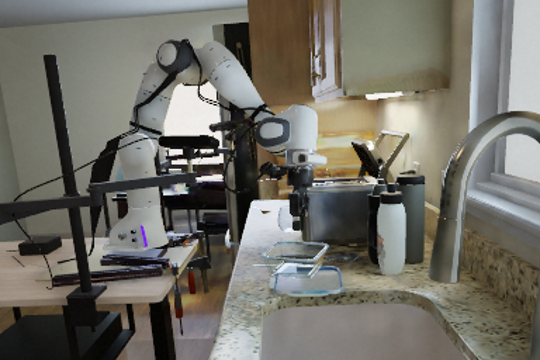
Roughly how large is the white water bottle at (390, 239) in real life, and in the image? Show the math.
Real size ~ 18.3 cm
Edges: (390, 205), (390, 274)
Size in pixels = 274 - 205 = 69 px
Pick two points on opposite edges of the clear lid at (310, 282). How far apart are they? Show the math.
Real size ~ 18.2 cm
Edges: (272, 290), (341, 277)
Size in pixels = sqrt((341 - 272)**2 + (290 - 277)**2) = 70 px
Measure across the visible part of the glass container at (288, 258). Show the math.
Real size ~ 16.0 cm
Edges: (263, 257), (323, 261)
Size in pixels = sqrt((323 - 263)**2 + (261 - 257)**2) = 60 px
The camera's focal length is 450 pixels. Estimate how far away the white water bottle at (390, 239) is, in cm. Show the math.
Distance from the camera = focal length * real size / size in pixels = 450 * 18.3 / 69 = 119.3 cm
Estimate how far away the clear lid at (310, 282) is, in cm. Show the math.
Distance from the camera = focal length * real size / size in pixels = 450 * 18.2 / 70 = 117.0 cm
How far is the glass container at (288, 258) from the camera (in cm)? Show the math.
Distance from the camera = focal length * real size / size in pixels = 450 * 16.0 / 60 = 120.0 cm
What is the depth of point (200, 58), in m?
1.37
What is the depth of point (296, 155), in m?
1.25
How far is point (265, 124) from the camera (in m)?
1.28
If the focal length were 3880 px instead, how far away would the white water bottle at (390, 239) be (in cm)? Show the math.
Distance from the camera = focal length * real size / size in pixels = 3880 * 18.3 / 69 = 1029.0 cm
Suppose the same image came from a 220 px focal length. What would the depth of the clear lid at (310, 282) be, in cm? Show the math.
Distance from the camera = focal length * real size / size in pixels = 220 * 18.2 / 70 = 57.2 cm
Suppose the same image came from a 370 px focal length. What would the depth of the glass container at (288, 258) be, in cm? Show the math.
Distance from the camera = focal length * real size / size in pixels = 370 * 16.0 / 60 = 98.7 cm
